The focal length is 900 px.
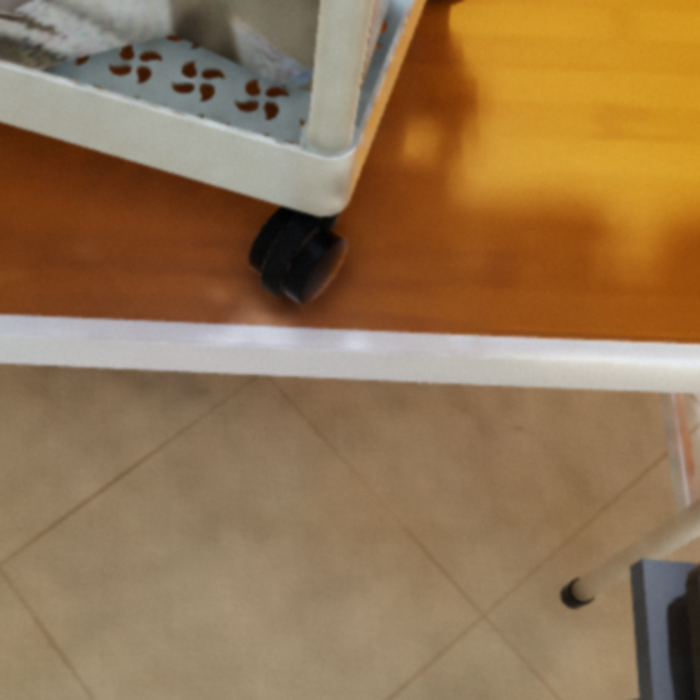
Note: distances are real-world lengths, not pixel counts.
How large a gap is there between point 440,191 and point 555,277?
0.210 ft

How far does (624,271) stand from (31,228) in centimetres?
26.0

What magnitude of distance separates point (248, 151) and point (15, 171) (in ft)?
0.440

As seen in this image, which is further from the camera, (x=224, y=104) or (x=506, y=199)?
(x=506, y=199)

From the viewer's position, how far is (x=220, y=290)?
0.386 metres

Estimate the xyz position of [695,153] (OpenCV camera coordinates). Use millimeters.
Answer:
(157, -89, 445)

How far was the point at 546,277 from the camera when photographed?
0.405 meters

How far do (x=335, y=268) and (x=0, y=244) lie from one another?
0.482 feet

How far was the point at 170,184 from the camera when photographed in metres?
0.408

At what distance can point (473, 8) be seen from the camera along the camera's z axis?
47.5 centimetres

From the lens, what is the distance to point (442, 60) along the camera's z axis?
1.500 feet

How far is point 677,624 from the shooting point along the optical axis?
33.3 cm

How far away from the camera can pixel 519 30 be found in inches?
18.54

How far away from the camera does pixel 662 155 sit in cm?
44.2

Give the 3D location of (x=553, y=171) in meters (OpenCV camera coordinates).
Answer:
(0.091, -0.080, 0.432)
